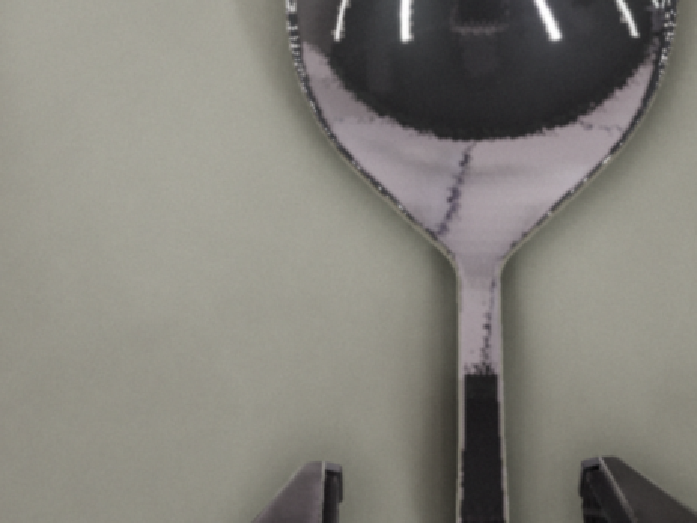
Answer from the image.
From the viewpoint of this photo, the metal spoon near (447, 23) is thirteen centimetres away.
Measured in 3D, the distance from the surface at (68, 466) to the metal spoon near (447, 23) is seven centimetres.
The 3D distance between the surface at (636, 183) and the surface at (194, 18) comes to six centimetres.
Along the camera's viewing axis, the surface at (362, 29) is twelve centimetres out.
